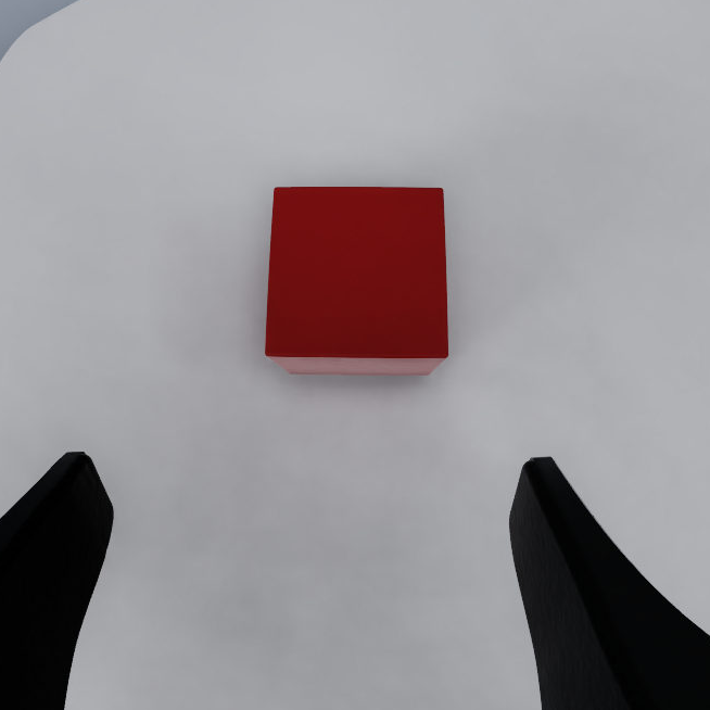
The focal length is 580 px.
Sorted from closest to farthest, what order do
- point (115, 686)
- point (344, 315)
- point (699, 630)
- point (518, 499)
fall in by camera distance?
1. point (699, 630)
2. point (518, 499)
3. point (344, 315)
4. point (115, 686)

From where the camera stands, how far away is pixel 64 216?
0.202 meters

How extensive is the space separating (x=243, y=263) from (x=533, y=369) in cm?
10.8

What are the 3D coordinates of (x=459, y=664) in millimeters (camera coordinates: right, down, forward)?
(35, 109, 179)

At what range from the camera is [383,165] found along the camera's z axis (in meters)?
0.203

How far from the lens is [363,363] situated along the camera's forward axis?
158 mm

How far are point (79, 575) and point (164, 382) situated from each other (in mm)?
96

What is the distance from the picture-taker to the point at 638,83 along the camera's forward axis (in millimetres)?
206

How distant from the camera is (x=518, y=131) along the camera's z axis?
8.02 inches

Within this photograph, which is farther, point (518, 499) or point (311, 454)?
point (311, 454)

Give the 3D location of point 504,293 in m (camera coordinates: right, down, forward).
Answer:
(0.052, -0.021, 0.196)

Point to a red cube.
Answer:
[381,269]

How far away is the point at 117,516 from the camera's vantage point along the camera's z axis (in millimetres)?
188

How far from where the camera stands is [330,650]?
0.181 m

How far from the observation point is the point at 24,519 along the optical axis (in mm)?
91

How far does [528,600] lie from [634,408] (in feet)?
0.362

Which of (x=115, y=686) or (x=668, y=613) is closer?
(x=668, y=613)

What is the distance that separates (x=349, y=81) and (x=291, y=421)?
131mm
